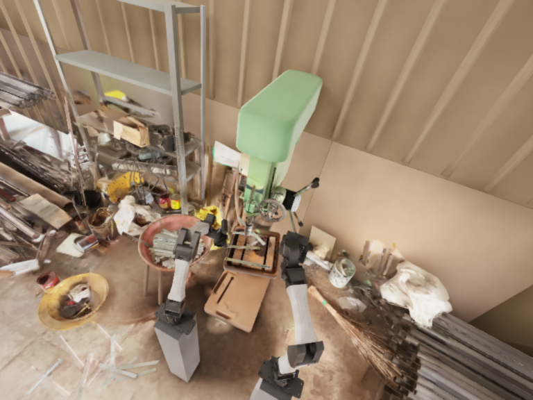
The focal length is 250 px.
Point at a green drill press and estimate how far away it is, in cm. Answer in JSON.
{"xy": [261, 142], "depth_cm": 101.6}
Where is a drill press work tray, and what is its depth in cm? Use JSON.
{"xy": [266, 258], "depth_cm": 156.1}
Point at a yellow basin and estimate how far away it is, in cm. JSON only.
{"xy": [58, 301], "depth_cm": 185.6}
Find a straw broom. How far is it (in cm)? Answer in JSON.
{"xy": [325, 304], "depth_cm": 219.1}
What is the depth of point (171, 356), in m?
1.423
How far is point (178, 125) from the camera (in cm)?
176.7
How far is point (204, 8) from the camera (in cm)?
151.7
